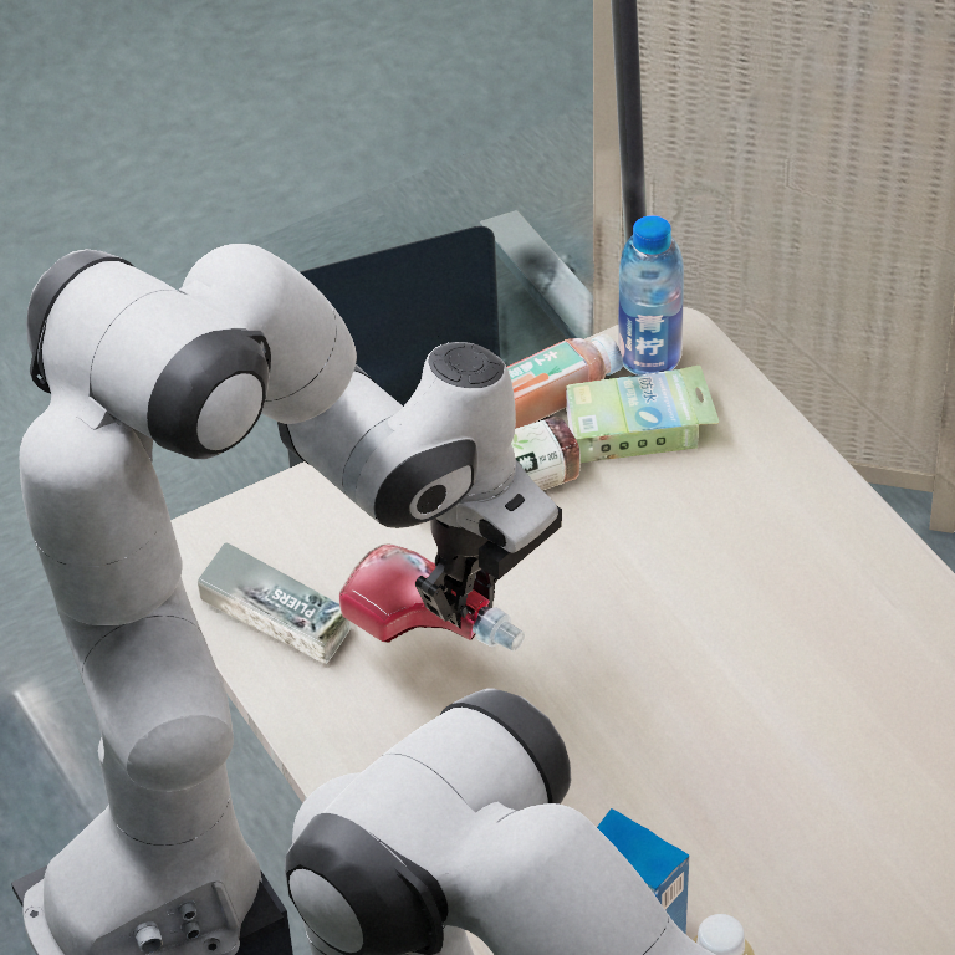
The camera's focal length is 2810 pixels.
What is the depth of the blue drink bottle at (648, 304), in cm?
303.3
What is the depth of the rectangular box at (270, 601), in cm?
300.8
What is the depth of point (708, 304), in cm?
374.4
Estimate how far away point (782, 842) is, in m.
2.679
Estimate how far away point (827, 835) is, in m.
2.684
